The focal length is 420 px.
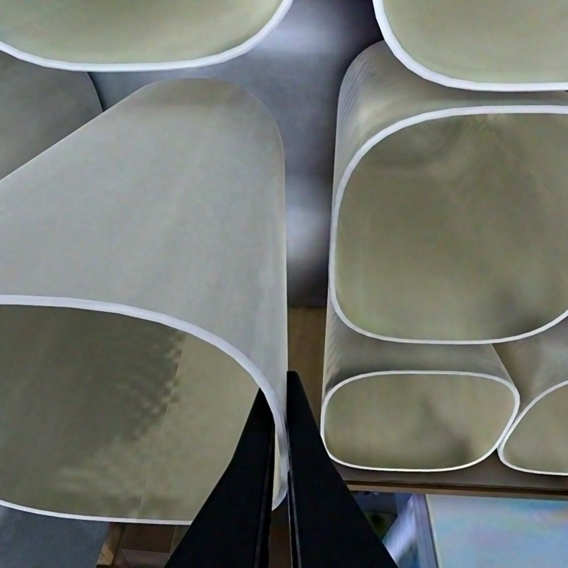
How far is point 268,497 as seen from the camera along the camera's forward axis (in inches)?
4.28

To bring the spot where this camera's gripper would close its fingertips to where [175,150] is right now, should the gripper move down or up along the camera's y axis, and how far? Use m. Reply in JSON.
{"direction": "up", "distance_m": 0.070}

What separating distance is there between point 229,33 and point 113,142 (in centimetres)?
5.1

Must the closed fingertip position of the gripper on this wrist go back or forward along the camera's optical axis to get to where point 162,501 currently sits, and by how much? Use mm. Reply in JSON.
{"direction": "forward", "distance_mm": 20}

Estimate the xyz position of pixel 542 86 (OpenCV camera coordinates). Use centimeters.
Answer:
(7.4, -5.7, 12.0)

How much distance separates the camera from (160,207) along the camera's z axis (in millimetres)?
97

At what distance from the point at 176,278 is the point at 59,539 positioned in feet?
2.66

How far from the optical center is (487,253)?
0.735ft

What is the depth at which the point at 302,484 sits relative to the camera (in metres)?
0.08

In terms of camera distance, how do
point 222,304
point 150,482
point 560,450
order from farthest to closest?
point 560,450
point 150,482
point 222,304

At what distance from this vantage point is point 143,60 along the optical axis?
0.405 feet

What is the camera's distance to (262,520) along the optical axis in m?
0.08

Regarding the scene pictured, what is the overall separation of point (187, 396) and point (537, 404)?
10.30 inches

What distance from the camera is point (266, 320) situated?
94 mm

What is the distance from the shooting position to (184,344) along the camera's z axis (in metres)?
0.19

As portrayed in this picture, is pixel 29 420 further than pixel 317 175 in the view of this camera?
No

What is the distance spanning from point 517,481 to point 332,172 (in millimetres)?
252

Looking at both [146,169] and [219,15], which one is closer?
[146,169]

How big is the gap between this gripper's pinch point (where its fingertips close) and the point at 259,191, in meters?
0.06

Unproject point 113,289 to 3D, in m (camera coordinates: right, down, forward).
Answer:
(-0.030, 0.001, 0.073)

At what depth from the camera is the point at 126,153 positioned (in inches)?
4.76

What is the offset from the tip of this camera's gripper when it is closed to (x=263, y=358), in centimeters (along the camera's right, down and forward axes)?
(-0.3, -1.5, -3.9)

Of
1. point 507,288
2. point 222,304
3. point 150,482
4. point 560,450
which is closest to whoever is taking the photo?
point 222,304

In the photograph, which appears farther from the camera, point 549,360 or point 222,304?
point 549,360

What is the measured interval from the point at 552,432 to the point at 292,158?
0.873 feet

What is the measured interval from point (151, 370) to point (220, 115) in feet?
0.36

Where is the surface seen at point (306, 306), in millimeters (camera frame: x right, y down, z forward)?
(22, 22, 412)
